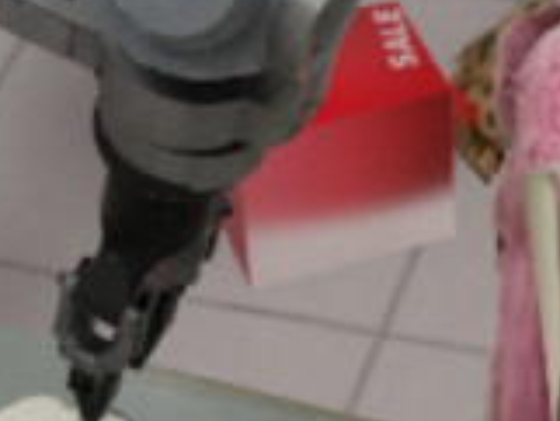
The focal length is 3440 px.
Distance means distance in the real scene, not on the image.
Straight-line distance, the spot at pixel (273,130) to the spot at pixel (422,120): 4.2 feet.
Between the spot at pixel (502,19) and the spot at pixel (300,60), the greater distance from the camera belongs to the spot at pixel (502,19).
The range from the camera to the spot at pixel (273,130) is 4.6 feet.
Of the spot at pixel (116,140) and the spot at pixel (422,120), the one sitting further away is the spot at pixel (422,120).
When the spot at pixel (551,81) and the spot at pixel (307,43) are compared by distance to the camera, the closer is the spot at pixel (307,43).
